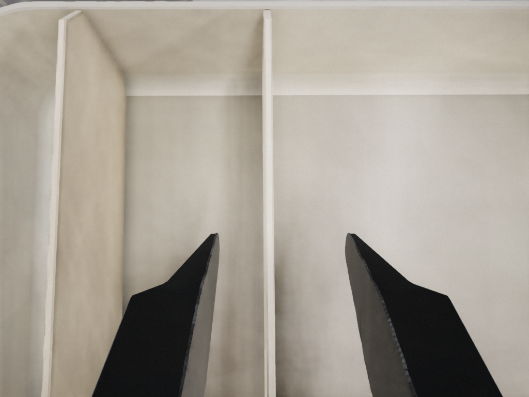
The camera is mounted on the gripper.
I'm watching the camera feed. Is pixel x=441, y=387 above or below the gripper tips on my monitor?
below
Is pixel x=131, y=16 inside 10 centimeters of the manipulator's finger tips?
yep
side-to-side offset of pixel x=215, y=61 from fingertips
2.1 centimeters left
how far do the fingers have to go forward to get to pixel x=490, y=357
around 2.1 centimeters
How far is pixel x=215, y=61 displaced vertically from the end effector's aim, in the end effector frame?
3.2 centimeters up
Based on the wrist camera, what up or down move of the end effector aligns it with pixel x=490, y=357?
6.2 centimeters down
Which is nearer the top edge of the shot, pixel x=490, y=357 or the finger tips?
the finger tips
